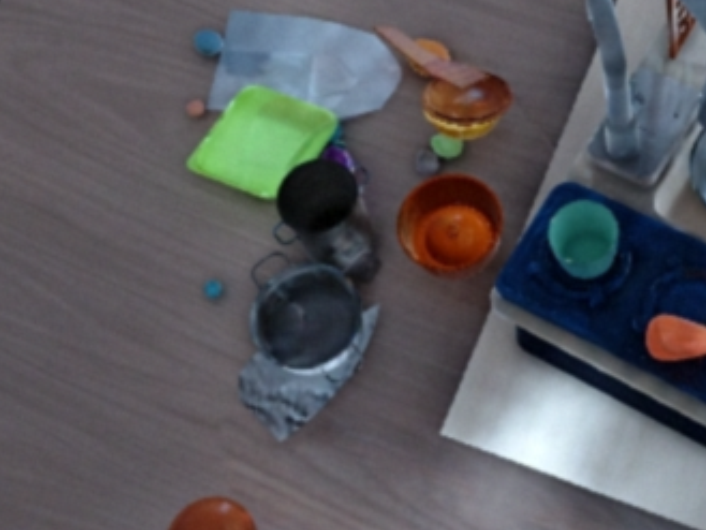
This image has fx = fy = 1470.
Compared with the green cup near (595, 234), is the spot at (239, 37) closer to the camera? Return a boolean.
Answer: false
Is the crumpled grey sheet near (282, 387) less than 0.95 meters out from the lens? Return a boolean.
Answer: false
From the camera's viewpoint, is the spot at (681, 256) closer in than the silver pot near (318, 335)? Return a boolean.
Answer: true
